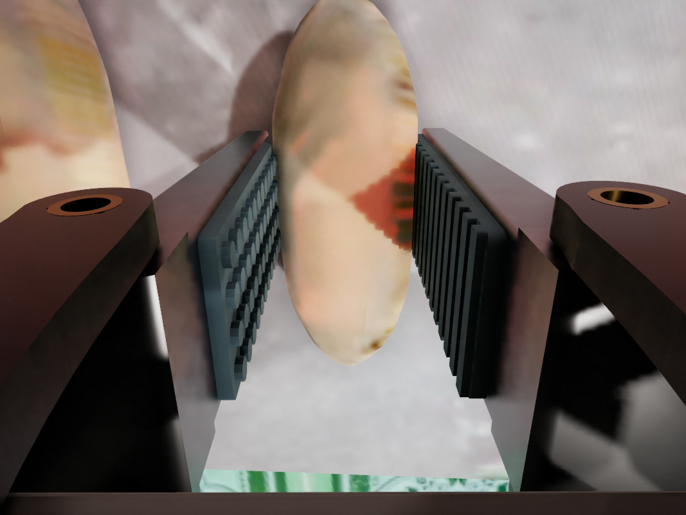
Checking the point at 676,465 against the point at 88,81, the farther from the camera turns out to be the point at 88,81.
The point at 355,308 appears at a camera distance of 10.3 cm.
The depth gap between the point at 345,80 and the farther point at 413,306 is 5.5 cm.
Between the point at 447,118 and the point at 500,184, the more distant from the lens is the point at 447,118.
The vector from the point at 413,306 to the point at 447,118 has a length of 5.0 cm.
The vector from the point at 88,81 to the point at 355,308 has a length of 6.9 cm.
